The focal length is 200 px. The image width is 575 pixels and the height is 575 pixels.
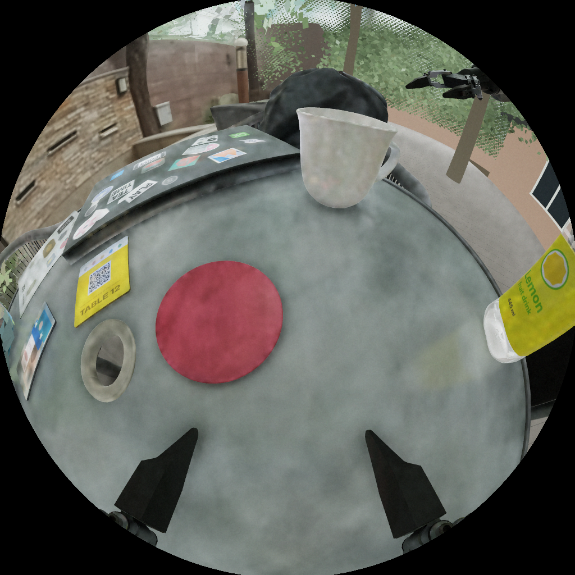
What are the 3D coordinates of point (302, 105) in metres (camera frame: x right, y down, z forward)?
(0.037, -0.452, 0.352)

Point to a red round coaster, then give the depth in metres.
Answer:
[208, 320], 0.124 metres

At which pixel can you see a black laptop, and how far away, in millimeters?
(152, 176), 210 millimeters

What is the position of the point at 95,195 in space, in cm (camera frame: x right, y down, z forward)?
(-33.5, -16.0, 20.7)

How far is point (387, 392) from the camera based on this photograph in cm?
10.2

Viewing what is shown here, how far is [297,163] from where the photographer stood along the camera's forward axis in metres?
0.244

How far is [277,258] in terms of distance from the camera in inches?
6.23

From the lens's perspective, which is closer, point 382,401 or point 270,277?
point 382,401

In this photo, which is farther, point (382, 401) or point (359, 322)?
point (359, 322)

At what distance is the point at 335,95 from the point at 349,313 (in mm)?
545

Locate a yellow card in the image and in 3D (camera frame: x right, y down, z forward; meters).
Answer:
[112, 275], at (-0.172, -0.011, 0.143)

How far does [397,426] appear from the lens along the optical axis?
8.9 centimetres

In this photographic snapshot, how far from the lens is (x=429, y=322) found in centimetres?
12.8

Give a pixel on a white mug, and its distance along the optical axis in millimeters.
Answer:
(351, 151), 129 millimeters

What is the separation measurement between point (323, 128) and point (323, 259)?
108 millimetres

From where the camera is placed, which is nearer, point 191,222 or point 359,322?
point 359,322

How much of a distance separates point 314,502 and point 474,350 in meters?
0.165

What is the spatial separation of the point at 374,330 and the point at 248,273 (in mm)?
98

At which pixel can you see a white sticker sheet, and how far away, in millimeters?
[69,224], 211 millimeters

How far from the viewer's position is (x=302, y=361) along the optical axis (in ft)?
0.374

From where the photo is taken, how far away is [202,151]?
246 millimetres

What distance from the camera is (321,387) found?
0.345 feet
